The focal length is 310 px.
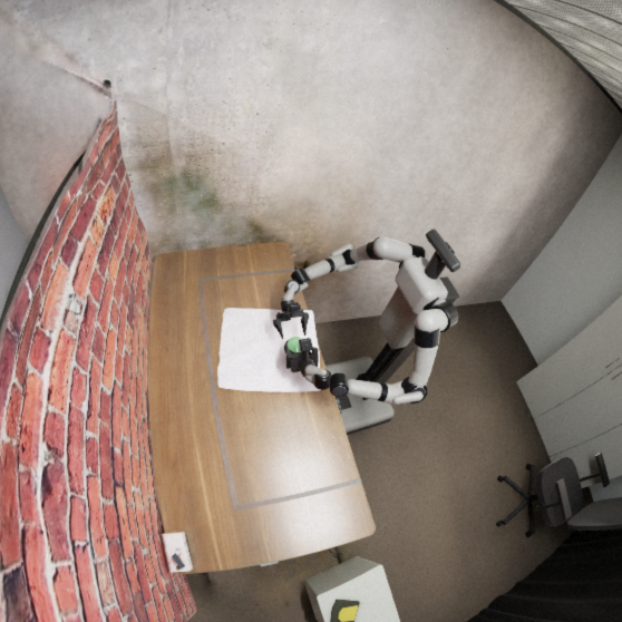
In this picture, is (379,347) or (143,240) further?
(379,347)

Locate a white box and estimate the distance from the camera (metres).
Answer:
(375, 586), 1.081 metres

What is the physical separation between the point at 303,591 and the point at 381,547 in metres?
0.564

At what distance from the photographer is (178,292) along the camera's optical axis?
1386 mm

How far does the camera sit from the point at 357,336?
8.141ft

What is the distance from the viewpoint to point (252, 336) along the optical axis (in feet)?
4.315

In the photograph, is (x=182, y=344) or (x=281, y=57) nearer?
(x=281, y=57)

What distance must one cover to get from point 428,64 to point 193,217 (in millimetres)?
1329

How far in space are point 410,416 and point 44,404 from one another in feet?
7.227

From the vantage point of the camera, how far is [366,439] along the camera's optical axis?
6.479ft

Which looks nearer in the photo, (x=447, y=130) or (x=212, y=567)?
(x=212, y=567)

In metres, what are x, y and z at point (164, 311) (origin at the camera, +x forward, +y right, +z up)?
(1.310, -0.667, 0.001)

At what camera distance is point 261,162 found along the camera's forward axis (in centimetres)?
128.0

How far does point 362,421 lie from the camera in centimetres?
185.3

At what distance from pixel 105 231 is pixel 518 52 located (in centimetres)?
198.0

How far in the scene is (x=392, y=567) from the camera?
1.446 meters

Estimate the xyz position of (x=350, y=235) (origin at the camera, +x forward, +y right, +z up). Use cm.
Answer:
(180.2, 23.4, 44.7)

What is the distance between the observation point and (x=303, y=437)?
1.092m
